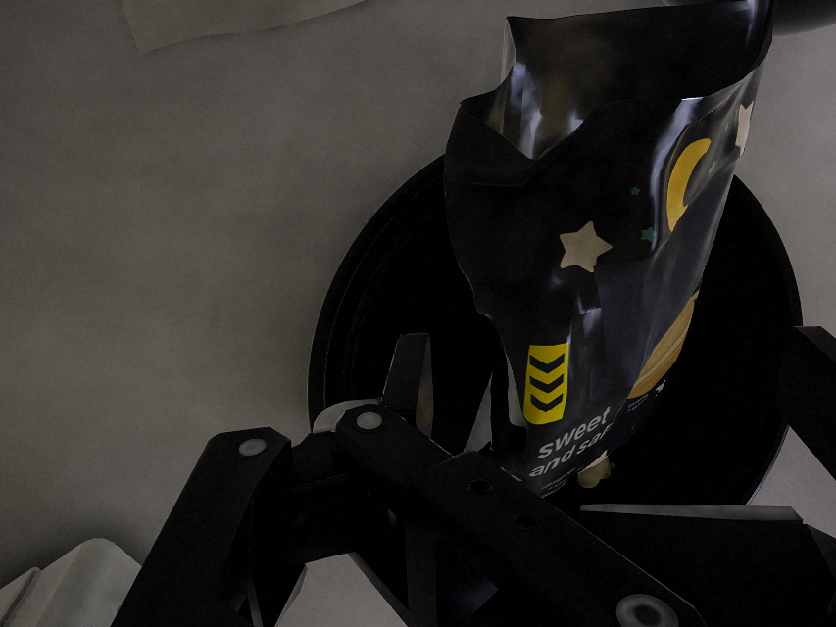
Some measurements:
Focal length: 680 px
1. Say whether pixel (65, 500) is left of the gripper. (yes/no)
yes
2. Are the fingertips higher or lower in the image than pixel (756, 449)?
higher
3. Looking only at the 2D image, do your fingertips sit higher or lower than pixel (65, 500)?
higher
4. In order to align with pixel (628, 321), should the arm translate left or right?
right
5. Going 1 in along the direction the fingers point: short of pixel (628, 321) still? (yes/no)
no
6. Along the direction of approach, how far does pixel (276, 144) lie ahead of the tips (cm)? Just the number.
10.0
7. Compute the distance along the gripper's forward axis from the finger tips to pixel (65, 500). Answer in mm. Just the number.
56
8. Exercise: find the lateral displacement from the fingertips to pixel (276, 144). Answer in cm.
10.2 left
